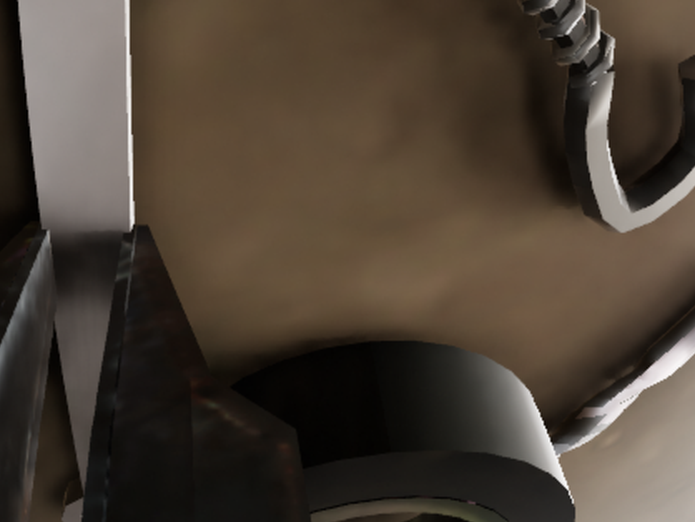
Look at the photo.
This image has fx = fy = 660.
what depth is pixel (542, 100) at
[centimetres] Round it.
7 cm

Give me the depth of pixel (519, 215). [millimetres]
80 mm

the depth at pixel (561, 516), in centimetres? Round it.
8 cm

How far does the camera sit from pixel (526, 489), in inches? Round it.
3 in

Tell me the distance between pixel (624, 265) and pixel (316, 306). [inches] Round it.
2 in

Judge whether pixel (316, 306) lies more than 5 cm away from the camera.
yes

